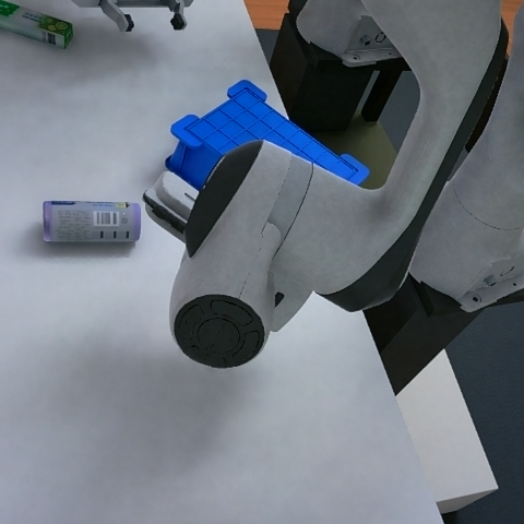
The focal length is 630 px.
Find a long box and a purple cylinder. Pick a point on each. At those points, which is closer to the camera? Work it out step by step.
Long box: at (13, 13), depth: about 93.7 cm
Purple cylinder: at (80, 219), depth: about 75.2 cm
Comparison: 75.2 < 93.7
Answer: purple cylinder
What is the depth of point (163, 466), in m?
0.67
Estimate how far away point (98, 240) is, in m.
0.78
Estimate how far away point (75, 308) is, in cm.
73.5
